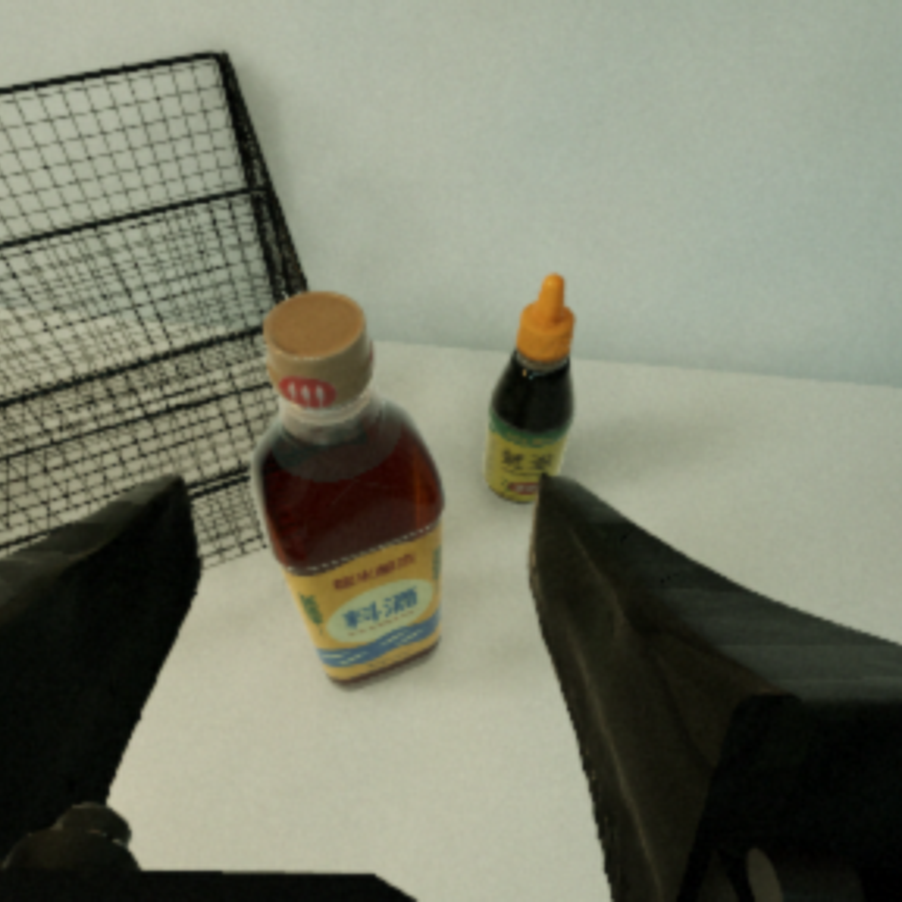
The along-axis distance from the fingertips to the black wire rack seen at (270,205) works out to 0.300 m.
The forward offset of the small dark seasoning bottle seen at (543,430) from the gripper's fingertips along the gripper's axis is 0.252 m.
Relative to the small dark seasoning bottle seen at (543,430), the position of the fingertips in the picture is lower.
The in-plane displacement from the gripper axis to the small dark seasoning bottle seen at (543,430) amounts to 0.092 m to the right and 0.091 m down.
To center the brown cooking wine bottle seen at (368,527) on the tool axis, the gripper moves 0.006 m to the left and 0.066 m down.
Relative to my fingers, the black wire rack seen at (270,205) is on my left.
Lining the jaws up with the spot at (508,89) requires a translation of 0.071 m to the right and 0.099 m up.
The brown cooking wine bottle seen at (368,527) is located 0.122 m from the end effector's fingertips.
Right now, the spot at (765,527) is 0.413 m from the gripper tips.
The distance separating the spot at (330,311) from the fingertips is 0.098 m.
